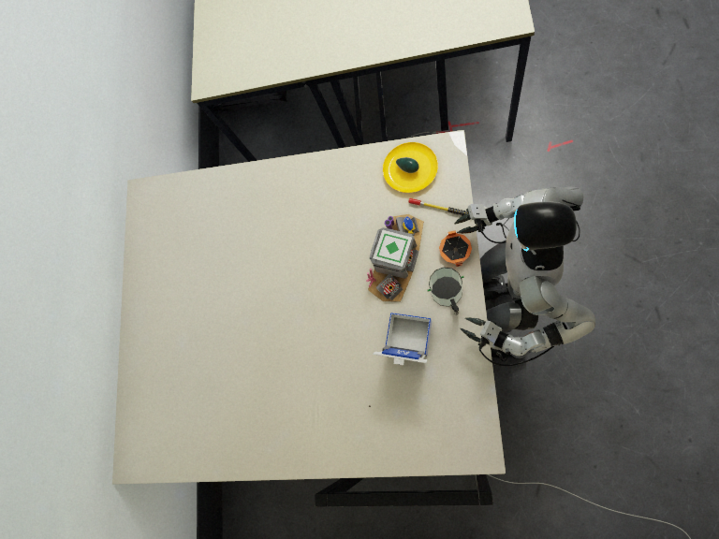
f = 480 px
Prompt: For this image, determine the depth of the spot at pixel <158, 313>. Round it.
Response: 1.8 m

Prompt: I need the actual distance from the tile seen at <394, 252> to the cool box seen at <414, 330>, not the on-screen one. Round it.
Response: 0.3 m

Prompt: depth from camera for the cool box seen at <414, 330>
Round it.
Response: 1.6 m

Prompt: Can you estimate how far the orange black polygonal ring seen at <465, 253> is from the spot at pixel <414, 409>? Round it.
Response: 0.5 m

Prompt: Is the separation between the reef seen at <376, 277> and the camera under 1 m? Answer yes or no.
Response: no

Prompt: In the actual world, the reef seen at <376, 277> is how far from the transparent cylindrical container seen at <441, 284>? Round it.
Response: 0.2 m

